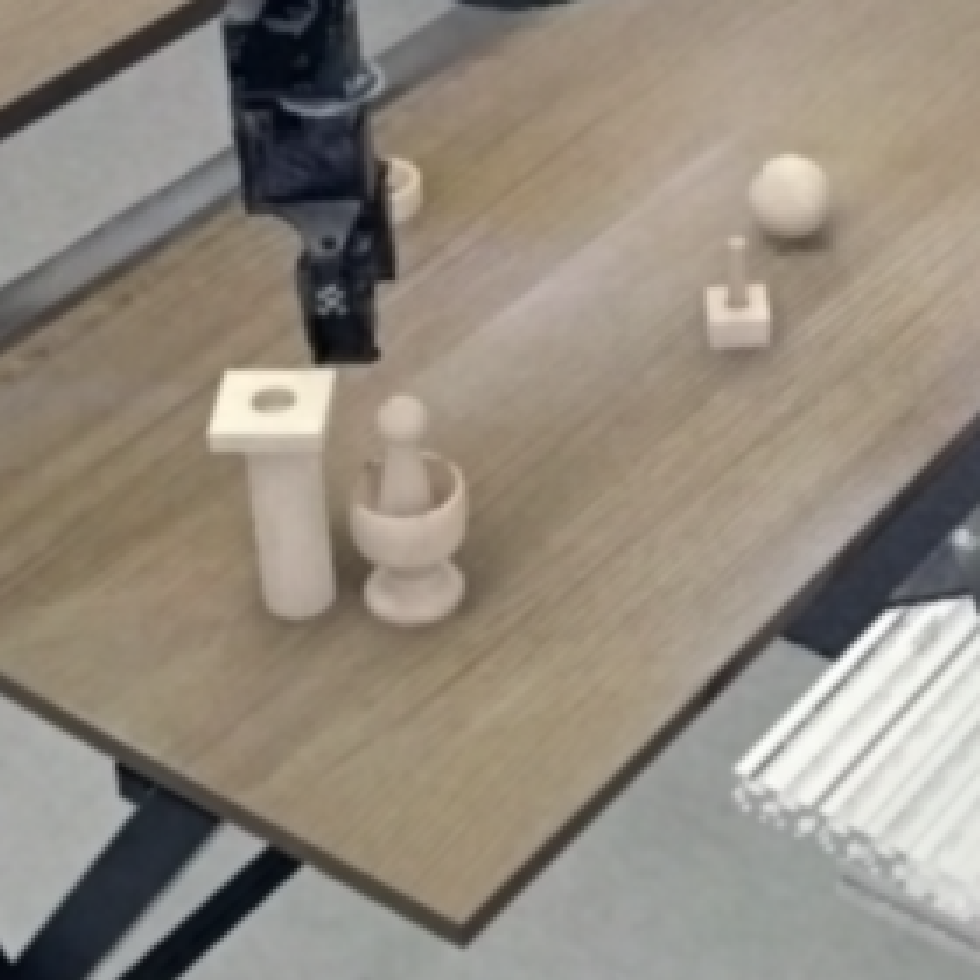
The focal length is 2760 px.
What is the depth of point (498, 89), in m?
1.498
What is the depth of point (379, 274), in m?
1.129
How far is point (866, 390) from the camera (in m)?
1.264
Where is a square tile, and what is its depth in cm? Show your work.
Pixel: (309, 393)
Edges: (213, 411), (331, 411)
Size in the image = 331 − 213 = 118 px
Real size ≈ 4.6 cm
Depth = focal length × real size / size in the image = 2760 × 4.6 / 118 = 107.6 cm
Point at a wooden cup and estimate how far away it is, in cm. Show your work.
Pixel: (421, 554)
Edges: (353, 539), (462, 539)
Size in the image = 462 − 353 = 109 px
Real size ≈ 4.3 cm
Depth = focal length × real size / size in the image = 2760 × 4.3 / 109 = 108.9 cm
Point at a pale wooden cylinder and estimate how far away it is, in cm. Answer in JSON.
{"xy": [271, 477], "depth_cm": 109.2}
